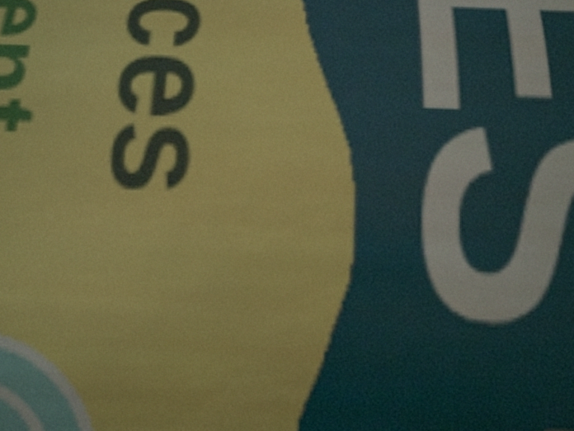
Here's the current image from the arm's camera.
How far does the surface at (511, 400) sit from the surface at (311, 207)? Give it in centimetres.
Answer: 3 cm
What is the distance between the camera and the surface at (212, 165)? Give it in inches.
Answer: 4 in
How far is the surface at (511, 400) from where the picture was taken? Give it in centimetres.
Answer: 10 cm
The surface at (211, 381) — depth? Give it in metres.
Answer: 0.10 m
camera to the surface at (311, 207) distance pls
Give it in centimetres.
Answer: 10 cm
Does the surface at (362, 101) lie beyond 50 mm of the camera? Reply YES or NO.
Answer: YES
